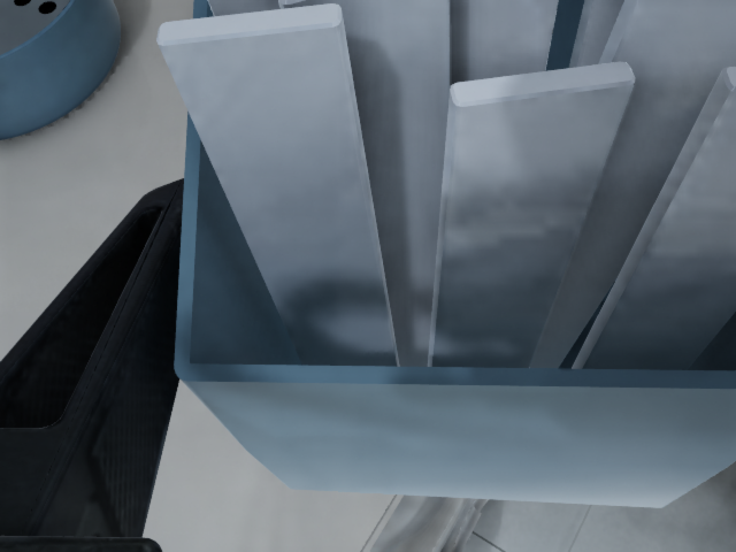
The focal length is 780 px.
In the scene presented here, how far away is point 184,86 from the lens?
75mm

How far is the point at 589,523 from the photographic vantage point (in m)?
1.120

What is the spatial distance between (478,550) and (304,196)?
43.64 inches

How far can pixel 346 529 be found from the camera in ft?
0.883

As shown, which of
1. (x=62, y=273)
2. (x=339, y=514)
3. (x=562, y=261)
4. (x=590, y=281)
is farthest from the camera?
(x=62, y=273)

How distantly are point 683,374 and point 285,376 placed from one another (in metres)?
0.045

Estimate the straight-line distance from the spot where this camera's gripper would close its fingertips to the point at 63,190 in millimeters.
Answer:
273

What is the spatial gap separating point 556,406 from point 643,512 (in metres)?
1.142

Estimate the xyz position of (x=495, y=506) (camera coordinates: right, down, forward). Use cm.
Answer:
(18.6, 33.7, 114.0)

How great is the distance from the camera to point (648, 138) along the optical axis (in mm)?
95

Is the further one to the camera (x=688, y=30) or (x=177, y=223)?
(x=177, y=223)

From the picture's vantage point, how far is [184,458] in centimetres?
28.5

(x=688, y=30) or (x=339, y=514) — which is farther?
(x=339, y=514)

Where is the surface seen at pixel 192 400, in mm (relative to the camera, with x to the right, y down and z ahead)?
(-66, 47, 295)

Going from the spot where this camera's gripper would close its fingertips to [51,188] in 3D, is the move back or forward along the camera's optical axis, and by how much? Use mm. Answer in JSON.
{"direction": "forward", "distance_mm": 227}

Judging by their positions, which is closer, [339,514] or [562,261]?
[562,261]

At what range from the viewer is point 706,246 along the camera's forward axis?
8.7 cm

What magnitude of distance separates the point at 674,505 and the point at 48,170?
3.418 ft

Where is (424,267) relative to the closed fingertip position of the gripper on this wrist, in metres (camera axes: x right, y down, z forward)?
(-0.006, 0.009, 0.001)

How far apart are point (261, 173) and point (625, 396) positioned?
4.9cm

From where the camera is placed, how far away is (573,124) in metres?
0.075

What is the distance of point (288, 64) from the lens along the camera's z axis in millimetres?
73

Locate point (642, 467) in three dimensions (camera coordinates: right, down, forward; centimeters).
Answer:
(4.2, 2.9, 11.8)

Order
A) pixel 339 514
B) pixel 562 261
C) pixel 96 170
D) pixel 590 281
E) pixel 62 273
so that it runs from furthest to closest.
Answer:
pixel 96 170, pixel 62 273, pixel 339 514, pixel 590 281, pixel 562 261

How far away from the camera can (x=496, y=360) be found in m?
0.124

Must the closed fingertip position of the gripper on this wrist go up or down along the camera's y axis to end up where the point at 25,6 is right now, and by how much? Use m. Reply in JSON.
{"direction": "up", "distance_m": 0.107}

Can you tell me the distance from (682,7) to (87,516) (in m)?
0.078
